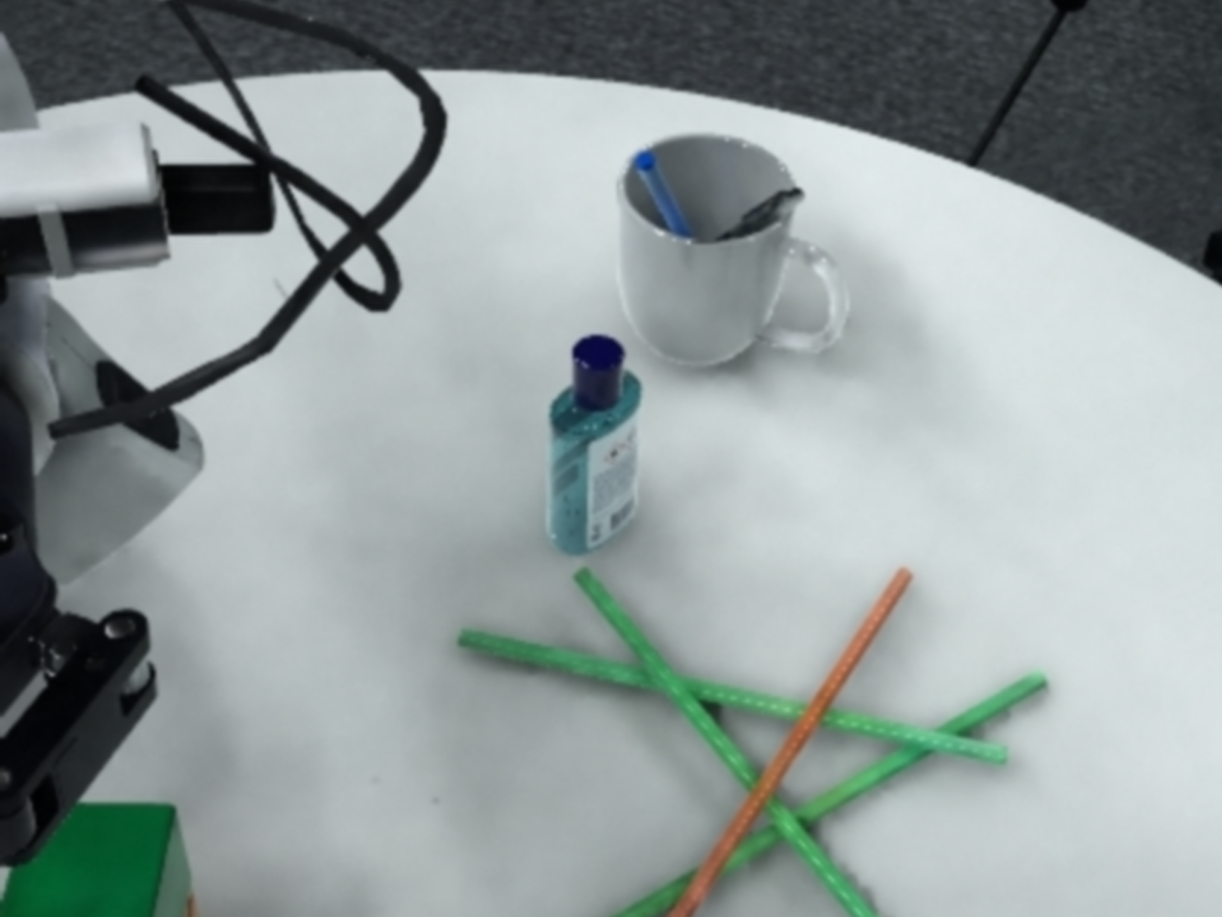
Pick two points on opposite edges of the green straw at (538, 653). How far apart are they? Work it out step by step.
Actual size: about 9.0 cm
Endpoints: (458, 636), (654, 679)
Size in the image = sqrt((654 - 458)^2 + (679 - 636)^2) = 201 px
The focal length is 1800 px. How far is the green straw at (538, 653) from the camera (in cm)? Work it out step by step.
Depth = focal length * actual size / size in the image = 1800 * 9.0 / 201 = 80.6 cm
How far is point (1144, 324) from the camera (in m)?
1.010
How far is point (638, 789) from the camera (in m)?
0.764
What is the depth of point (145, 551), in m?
0.831
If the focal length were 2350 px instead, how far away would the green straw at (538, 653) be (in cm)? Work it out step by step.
Depth = focal length * actual size / size in the image = 2350 * 9.0 / 201 = 105.2 cm
